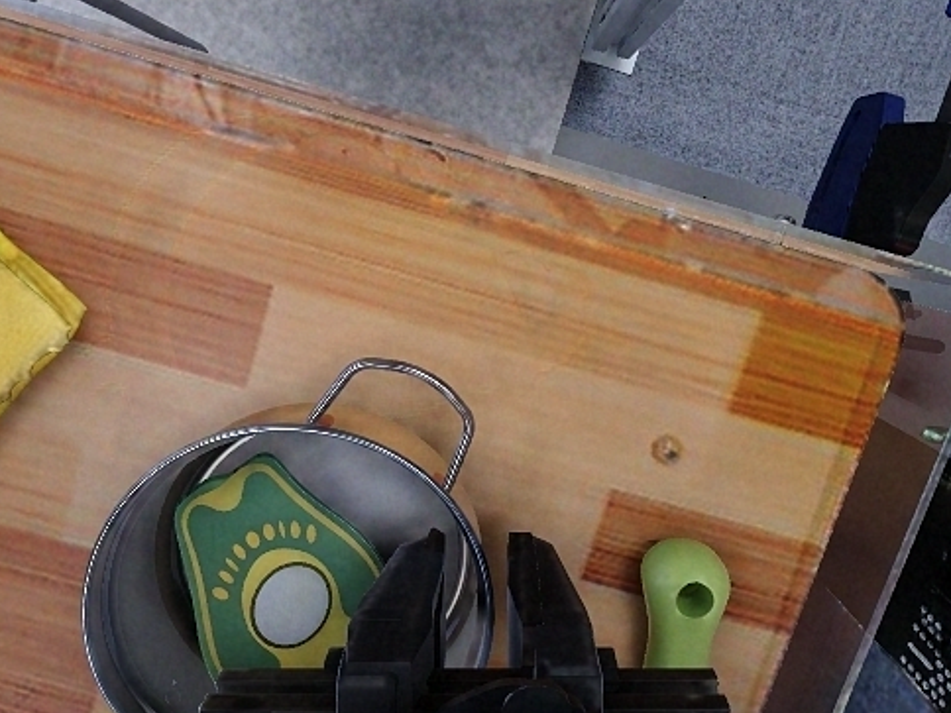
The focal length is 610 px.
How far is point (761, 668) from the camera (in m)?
0.19
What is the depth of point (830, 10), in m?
0.68
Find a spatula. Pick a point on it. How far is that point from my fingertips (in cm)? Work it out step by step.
Where the fingertips would meet: pixel (478, 569), depth ≈ 16.1 cm
Spatula: pixel (674, 602), depth ≈ 16.4 cm
Ahead = object depth − fingertip depth = 16.4 − 16.1 = 0.3 cm
Right of the fingertips ≈ 5.3 cm
Down from the fingertips ≈ 1.0 cm
Total distance = √(ahead² + right² + down²) = √(0.3² + 5.3² + 1.0²) = 5.4 cm
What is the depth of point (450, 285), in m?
0.17
